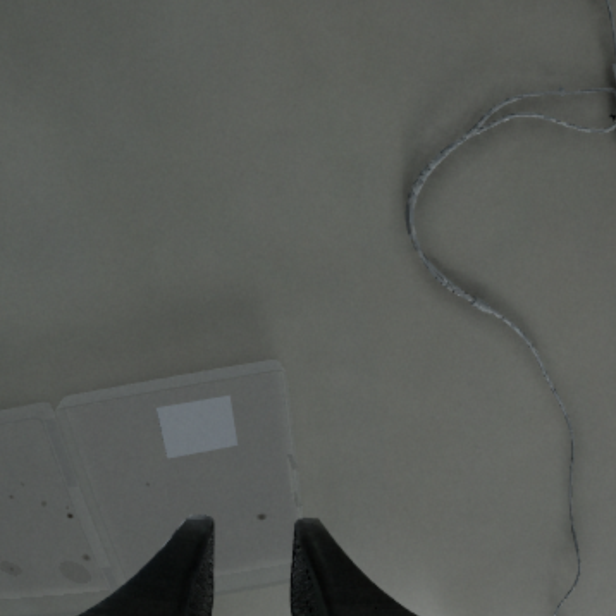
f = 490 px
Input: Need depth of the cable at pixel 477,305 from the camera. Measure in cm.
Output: 20.2 centimetres from the camera.
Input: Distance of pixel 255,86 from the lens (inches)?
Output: Roughly 6.6 inches.
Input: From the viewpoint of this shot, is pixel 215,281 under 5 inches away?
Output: No.
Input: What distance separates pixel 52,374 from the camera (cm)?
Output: Pixel 52,374 sits about 17.5 centimetres away.
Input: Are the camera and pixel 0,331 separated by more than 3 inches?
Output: Yes.
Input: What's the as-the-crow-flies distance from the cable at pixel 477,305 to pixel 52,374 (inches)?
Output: They're about 7.0 inches apart.
